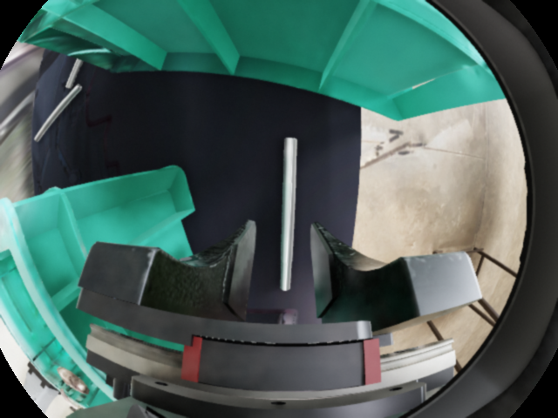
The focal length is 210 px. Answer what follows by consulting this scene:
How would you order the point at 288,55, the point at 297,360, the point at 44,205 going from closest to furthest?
the point at 297,360, the point at 44,205, the point at 288,55

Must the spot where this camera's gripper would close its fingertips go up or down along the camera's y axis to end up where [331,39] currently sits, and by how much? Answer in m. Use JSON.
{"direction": "up", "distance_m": 0.104}

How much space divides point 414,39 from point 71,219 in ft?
0.557

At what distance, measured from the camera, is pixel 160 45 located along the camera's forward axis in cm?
12.7

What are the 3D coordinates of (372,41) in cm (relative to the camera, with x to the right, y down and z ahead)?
(4.9, -8.8, 8.1)

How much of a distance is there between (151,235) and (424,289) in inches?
5.23

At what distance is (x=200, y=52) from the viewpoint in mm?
145

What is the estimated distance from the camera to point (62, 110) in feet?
0.506

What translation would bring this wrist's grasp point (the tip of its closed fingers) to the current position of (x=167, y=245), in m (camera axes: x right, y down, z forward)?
(-0.092, 0.022, 0.011)

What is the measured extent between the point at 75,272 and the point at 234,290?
7.8 centimetres

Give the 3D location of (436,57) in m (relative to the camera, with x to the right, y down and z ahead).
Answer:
(0.079, -0.076, 0.068)

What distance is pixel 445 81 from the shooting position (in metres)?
0.083

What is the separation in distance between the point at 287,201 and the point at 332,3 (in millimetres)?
138

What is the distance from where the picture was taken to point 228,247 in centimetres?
9.5

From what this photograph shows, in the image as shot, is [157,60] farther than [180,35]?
Yes

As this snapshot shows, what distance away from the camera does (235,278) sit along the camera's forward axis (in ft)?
0.304

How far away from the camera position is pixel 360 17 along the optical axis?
0.168 feet

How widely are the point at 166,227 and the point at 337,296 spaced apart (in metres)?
0.116

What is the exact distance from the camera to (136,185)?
11.8 centimetres

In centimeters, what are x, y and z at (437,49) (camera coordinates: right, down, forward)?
(7.5, -7.6, 6.2)

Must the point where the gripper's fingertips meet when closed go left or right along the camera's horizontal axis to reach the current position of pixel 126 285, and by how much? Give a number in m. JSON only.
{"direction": "left", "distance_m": 0.030}

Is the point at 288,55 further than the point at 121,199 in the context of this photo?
Yes

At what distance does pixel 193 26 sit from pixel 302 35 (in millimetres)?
72

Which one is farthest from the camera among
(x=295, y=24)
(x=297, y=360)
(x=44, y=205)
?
(x=295, y=24)

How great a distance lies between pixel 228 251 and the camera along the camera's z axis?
0.299ft

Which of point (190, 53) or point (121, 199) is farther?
point (190, 53)

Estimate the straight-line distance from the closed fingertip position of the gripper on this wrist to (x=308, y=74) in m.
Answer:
0.118
